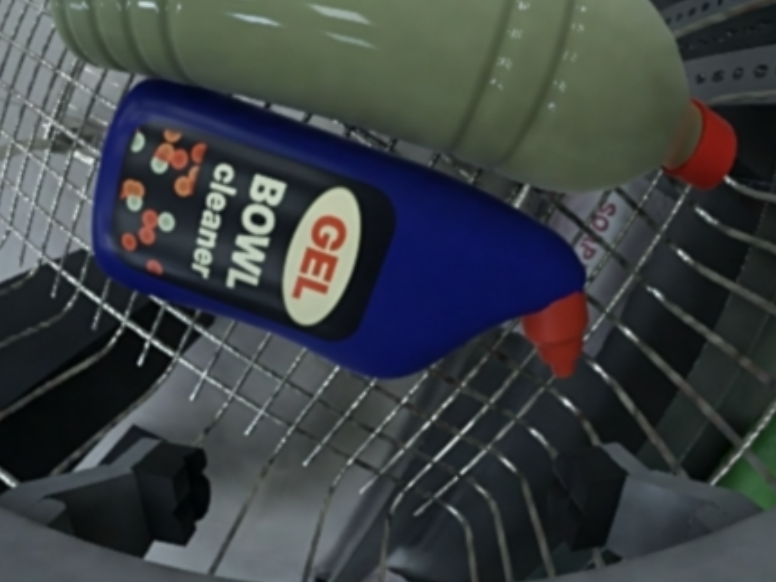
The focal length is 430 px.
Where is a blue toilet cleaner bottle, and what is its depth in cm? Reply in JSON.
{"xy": [371, 256], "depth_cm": 14.0}
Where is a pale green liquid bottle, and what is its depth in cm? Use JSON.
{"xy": [494, 60], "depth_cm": 9.1}
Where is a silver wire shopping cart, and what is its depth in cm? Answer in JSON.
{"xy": [60, 137], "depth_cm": 54.7}
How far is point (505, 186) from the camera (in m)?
0.59
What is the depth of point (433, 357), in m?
0.15
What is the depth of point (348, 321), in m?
0.15
